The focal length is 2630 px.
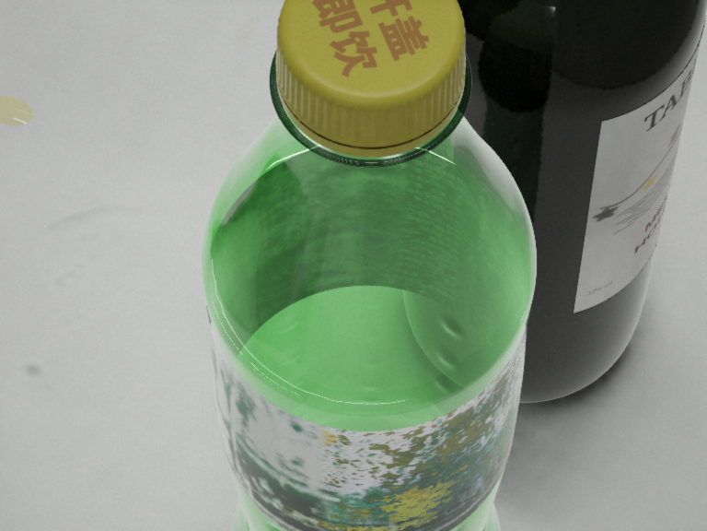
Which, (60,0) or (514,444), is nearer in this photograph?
(514,444)

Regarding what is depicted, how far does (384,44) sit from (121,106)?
0.944ft

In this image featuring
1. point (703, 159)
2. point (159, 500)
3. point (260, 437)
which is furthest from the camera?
point (703, 159)

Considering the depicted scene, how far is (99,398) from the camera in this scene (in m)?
0.654

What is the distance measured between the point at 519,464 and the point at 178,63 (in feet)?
0.477

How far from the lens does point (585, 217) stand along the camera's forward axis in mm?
567

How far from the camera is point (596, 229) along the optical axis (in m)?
0.573

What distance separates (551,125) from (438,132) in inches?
4.38

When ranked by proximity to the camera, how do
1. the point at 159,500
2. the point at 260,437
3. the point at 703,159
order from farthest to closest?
1. the point at 703,159
2. the point at 159,500
3. the point at 260,437

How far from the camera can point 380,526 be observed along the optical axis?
1.696 feet

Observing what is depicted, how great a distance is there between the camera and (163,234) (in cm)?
67.6

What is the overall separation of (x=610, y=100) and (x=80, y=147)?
0.667 ft

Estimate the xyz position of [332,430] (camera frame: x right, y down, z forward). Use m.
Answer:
(-0.004, 0.030, 0.479)

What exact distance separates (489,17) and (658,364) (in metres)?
0.167

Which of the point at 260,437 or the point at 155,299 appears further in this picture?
the point at 155,299

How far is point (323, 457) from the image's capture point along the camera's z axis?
19.34 inches

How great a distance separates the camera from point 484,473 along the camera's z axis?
1.705 feet

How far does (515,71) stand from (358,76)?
0.373 feet

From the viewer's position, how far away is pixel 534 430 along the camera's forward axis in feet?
2.130

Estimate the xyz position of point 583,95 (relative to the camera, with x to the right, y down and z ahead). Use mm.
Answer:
(46, -34, 523)

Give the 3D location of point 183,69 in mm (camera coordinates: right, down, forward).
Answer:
(-45, -52, 699)

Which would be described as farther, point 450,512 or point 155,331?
point 155,331

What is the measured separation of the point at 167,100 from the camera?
0.695 m
